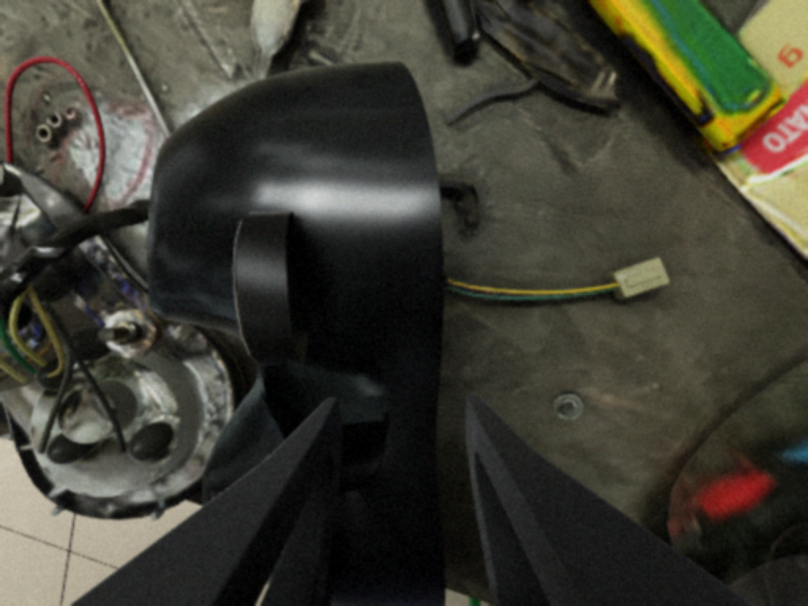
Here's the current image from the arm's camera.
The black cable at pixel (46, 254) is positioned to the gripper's left.
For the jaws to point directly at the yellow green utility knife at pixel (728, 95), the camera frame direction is up.
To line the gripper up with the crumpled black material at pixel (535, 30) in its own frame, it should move 0.061 metres to the right and 0.105 metres up.
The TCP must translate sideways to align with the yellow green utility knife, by 0.138 metres to the right.
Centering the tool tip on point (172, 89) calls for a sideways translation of 0.120 metres to the left.
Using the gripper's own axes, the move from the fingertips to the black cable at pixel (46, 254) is 0.137 metres to the left, 0.025 metres up and 0.060 metres forward.
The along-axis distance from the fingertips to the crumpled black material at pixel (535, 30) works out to 0.131 metres.
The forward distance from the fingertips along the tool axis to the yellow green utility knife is 0.103 metres.
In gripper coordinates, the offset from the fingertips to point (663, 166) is 0.128 metres to the right, 0.049 metres up and 0.115 metres forward.
